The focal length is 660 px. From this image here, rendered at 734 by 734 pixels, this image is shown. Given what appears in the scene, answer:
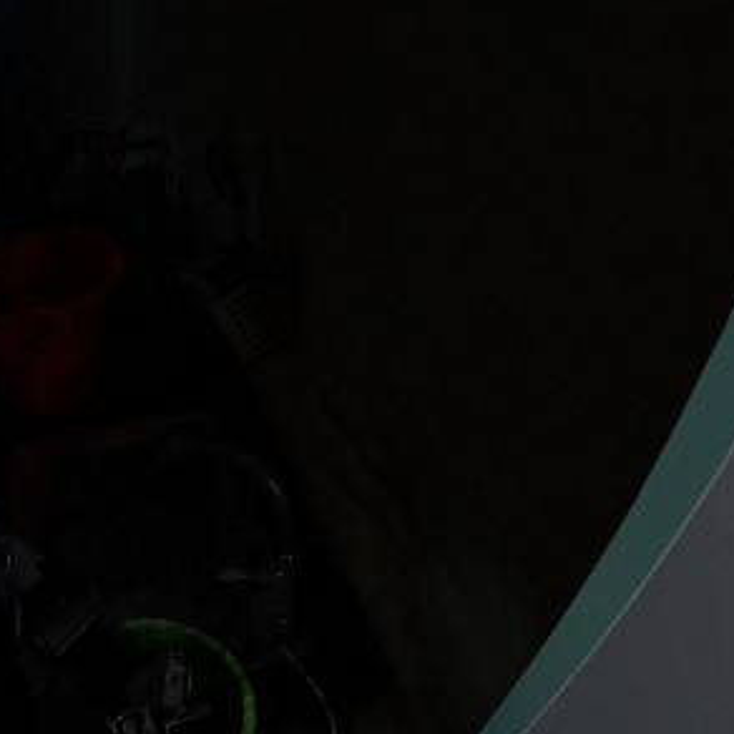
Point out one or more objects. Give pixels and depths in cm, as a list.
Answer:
- red bucket (61, 317): 105.0 cm

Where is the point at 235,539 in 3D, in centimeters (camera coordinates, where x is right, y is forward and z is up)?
(-22.1, 106.4, -28.7)

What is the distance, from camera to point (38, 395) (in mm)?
1178

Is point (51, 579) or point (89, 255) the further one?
point (89, 255)

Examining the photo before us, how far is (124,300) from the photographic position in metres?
1.48

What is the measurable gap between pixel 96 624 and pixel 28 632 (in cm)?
8.1

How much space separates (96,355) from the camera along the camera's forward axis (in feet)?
4.05

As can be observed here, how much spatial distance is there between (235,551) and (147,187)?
1251 millimetres

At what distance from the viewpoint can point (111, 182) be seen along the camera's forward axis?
188.0 centimetres

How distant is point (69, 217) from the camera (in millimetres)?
1590

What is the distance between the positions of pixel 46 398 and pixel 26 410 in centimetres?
7.1

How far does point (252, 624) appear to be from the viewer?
84.6 cm

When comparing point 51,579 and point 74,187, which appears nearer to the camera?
point 51,579

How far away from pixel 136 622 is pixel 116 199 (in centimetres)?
148.8

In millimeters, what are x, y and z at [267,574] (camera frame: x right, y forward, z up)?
(-132, 843, -276)

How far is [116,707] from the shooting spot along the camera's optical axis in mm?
556

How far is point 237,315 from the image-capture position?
916mm

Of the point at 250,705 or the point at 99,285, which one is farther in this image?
the point at 99,285
